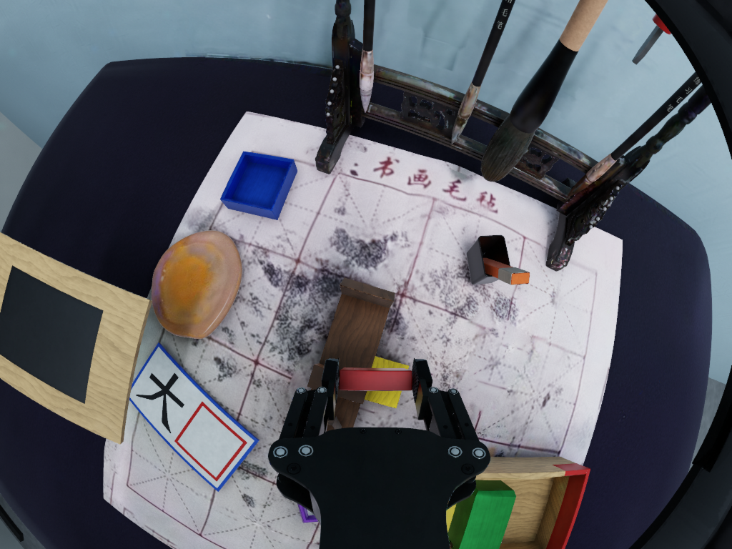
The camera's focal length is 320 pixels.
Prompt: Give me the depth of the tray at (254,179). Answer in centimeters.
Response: 30.2 cm from the camera.

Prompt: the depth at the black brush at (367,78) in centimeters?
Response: Approximately 22.0 cm.

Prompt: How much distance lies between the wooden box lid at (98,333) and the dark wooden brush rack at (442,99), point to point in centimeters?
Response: About 29.0 cm.

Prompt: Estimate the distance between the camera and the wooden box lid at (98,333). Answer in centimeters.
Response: The camera is 13.7 cm from the wooden box lid at (98,333).

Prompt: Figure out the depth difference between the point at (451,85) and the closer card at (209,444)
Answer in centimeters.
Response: Around 10.5 cm deeper.

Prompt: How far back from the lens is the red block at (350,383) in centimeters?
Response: That's 17.4 cm.

